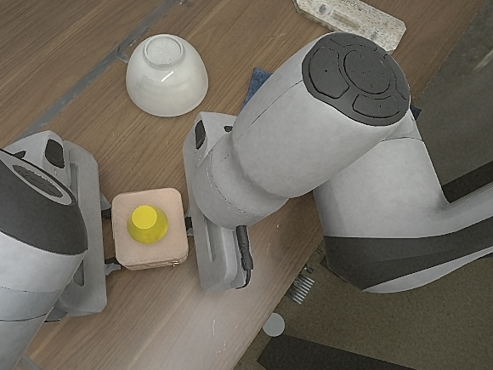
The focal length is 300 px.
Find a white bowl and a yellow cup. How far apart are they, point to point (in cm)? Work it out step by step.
White bowl: pixel (162, 74), depth ≈ 44.7 cm
Yellow cup: pixel (149, 218), depth ≈ 36.2 cm
Offset in the image plane ≈ 21.9 cm
Depth offset = 44.7 − 36.2 = 8.5 cm
Straight-line distance = √(offset in the image plane² + depth offset²) = √(21.9² + 8.5²) = 23.5 cm
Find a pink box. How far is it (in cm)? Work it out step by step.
Location: (175, 252)
Edges: (146, 190), (152, 267)
Size in pixels = √((152 − 146)² + (267 − 190)²) = 77 px
Actual size ≈ 10.5 cm
Distance = focal length × actual size ÷ size in pixels = 300 × 10.5 ÷ 77 = 40.9 cm
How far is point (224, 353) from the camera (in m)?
0.403
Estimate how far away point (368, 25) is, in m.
0.550
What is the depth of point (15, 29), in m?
0.528
